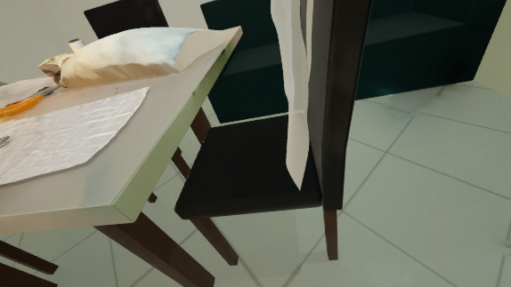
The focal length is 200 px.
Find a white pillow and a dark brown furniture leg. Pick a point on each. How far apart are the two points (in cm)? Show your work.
White pillow: at (178, 43), depth ≈ 45.0 cm
Dark brown furniture leg: at (52, 267), depth ≈ 97.2 cm
Difference across the image ≈ 123.8 cm
Depth difference = 97.2 - 45.0 = 52.2 cm
Distance = √(difference across the image² + depth difference²) = √(123.8² + 52.2²) = 134.4 cm
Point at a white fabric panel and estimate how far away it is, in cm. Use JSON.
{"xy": [26, 157], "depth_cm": 26.1}
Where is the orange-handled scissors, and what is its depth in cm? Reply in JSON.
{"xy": [23, 105], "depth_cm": 48.0}
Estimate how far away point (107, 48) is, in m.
0.465
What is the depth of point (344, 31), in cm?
26.5
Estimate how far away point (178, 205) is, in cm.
55.3
